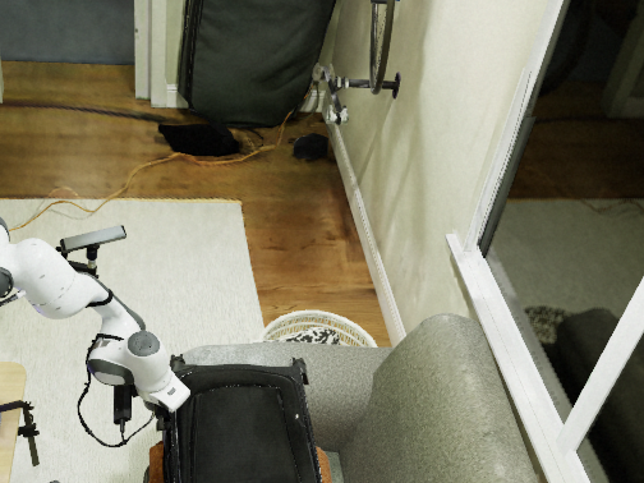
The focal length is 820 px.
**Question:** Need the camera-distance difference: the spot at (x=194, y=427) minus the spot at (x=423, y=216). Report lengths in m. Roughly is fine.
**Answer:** About -1.1 m.

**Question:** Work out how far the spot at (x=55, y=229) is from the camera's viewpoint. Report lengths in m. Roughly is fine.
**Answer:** It's about 3.8 m away.

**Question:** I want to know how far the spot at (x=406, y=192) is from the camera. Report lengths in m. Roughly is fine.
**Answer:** Approximately 3.4 m.

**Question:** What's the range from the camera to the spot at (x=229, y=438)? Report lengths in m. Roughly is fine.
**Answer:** Its depth is about 2.0 m.

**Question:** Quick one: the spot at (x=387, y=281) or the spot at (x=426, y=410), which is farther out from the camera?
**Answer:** The spot at (x=387, y=281) is the farther one.

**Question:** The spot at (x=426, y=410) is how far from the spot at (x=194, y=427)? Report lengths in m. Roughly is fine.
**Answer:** Around 0.6 m, point to point.

